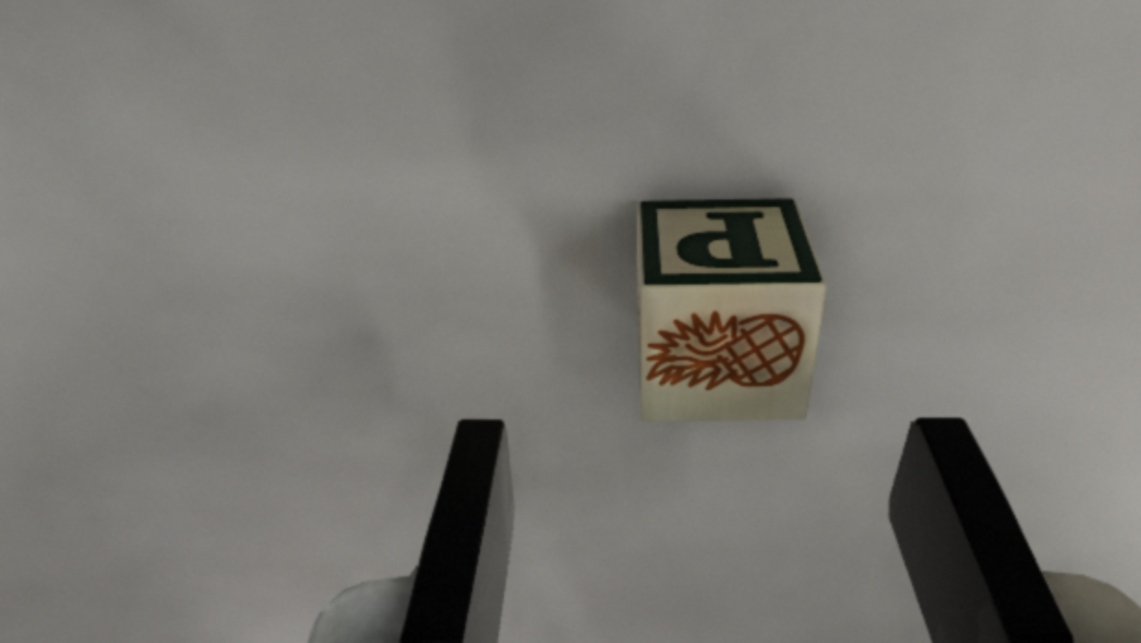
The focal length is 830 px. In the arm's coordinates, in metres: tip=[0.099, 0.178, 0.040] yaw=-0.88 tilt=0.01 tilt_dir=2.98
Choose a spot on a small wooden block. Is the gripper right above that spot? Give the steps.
Small wooden block: pixel (702, 263)
Where the gripper would land: (694, 379)
Offset right in the picture ~ 0.000 m
Offset up in the picture ~ 0.019 m
Picture right, in the arm's axes = (cos(yaw), sin(yaw)) = (cos(-0.88), sin(-0.88)) = (0.637, -0.771)
Picture up, in the arm's axes = (-sin(yaw), cos(yaw)) = (0.771, 0.637)
Move = offset right * picture right + offset up * picture up = 0.000 * (0.637, -0.771) + 0.019 * (0.771, 0.637) = (0.015, 0.012) m
Target = tip + move = (0.099, 0.178) + (0.015, 0.012) = (0.114, 0.190) m
Distance to move = sqrt(0.015**2 + 0.012**2) = 0.019 m
Lined up (within 0.02 m)? 0.019 < 0.02, so yes
